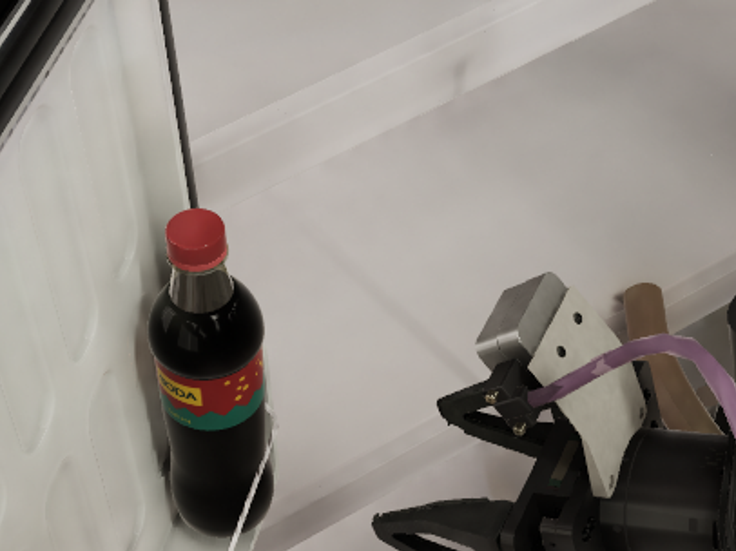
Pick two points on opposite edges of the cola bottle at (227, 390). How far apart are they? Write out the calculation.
Real size ≈ 5.9 cm
Opposite edges: (161, 401), (264, 384)
Apparent size = sqrt((264 - 161)^2 + (401 - 384)^2) = 104 px
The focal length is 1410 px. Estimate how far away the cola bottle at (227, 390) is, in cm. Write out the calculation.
Distance from the camera = focal length * real size / apparent size = 1410 * 5.9 / 104 = 80.0 cm
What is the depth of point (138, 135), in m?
0.728
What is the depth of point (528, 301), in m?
0.552
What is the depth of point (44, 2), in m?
0.587
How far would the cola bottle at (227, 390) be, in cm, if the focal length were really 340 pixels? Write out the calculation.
Distance from the camera = focal length * real size / apparent size = 340 * 5.9 / 104 = 19.3 cm
